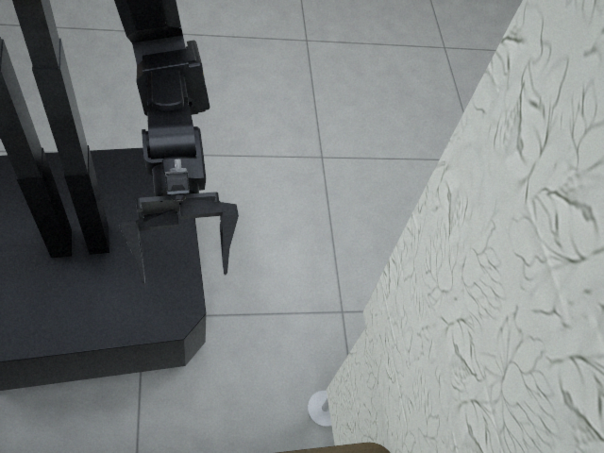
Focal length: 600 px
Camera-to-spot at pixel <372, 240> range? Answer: about 2.03 meters
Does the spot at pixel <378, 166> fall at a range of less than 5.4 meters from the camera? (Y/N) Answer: Y
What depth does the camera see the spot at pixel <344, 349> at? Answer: about 1.81 meters
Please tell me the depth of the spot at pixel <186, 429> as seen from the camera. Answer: about 1.63 meters
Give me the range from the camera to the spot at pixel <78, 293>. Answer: about 1.51 meters
